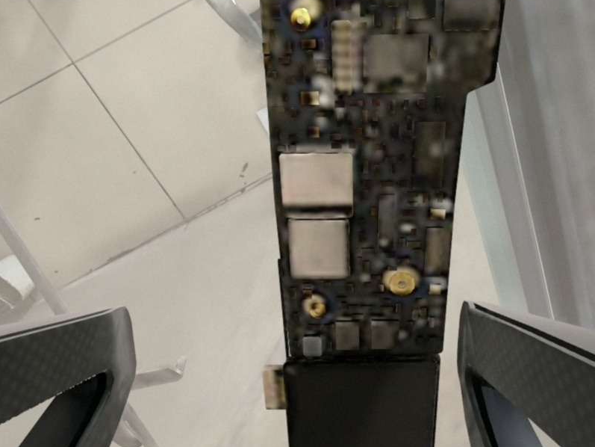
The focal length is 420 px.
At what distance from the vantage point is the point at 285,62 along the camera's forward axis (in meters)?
0.079

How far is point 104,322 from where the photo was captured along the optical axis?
69 mm

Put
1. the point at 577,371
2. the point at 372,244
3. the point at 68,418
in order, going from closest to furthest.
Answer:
the point at 577,371, the point at 68,418, the point at 372,244

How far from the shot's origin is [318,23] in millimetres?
76

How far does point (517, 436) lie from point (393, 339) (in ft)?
0.139

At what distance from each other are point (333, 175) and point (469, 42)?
0.036 meters

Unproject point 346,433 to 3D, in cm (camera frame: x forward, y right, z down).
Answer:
(11.2, 1.4, 5.4)

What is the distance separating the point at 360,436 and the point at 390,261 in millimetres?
50

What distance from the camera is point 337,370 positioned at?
104 millimetres

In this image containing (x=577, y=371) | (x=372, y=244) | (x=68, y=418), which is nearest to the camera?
(x=577, y=371)

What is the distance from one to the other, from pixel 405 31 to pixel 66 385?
0.077 meters

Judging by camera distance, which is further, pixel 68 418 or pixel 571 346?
pixel 68 418

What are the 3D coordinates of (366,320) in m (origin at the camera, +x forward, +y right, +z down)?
(0.101, 0.017, 0.023)

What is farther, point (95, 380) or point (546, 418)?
point (95, 380)

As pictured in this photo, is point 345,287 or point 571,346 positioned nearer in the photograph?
point 571,346

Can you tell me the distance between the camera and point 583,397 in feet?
0.112

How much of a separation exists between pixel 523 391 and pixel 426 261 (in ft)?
0.156

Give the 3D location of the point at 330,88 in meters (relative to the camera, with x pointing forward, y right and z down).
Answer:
(0.080, 0.007, -0.026)

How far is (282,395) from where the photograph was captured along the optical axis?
111 mm

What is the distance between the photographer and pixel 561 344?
0.041m

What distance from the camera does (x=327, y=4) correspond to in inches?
2.92

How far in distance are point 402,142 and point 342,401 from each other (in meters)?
0.067

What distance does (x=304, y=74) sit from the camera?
0.080 meters
